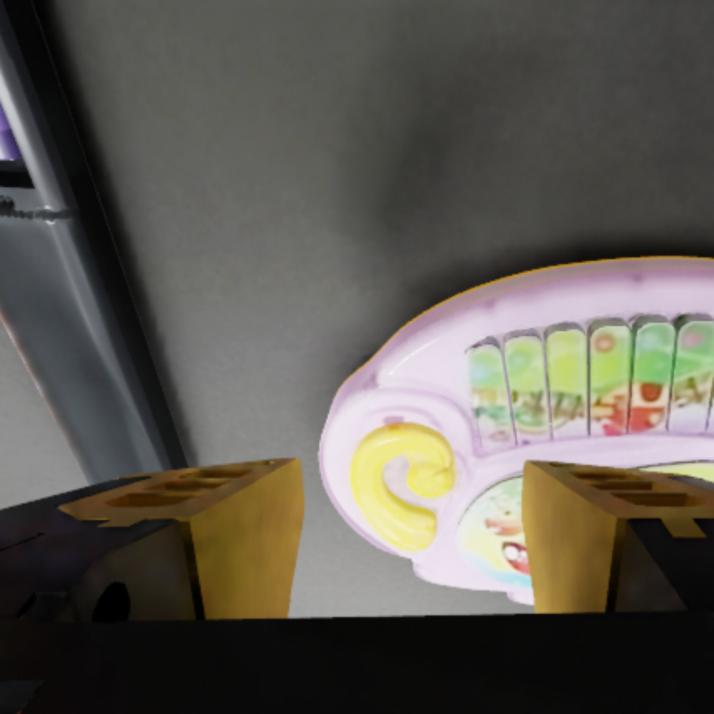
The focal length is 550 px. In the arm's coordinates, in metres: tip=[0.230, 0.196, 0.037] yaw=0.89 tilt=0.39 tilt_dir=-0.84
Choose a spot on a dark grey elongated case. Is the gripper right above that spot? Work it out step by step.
Dark grey elongated case: pixel (111, 390)
Spot straight below the gripper: (425, 355)
Error right in the image ≈ -0.107 m
Error up in the image ≈ -0.024 m
Image right, in the arm's axes = (cos(yaw), sin(yaw)) = (cos(0.89), sin(0.89)) = (0.629, 0.777)
Image up, in the arm's axes = (-sin(yaw), cos(yaw)) = (-0.777, 0.629)
Move = error right · image right + error up · image up = -0.107 · (0.629, 0.777) + (-0.024) · (-0.777, 0.629) = (-0.049, -0.098) m
Goal = tip + move = (0.230, 0.196) + (-0.049, -0.098) = (0.181, 0.098) m
Length of the move = √((-0.049)² + (-0.098)²) = 0.110 m
Lined up (within 0.02 m)? 0.110 ≥ 0.02, so no
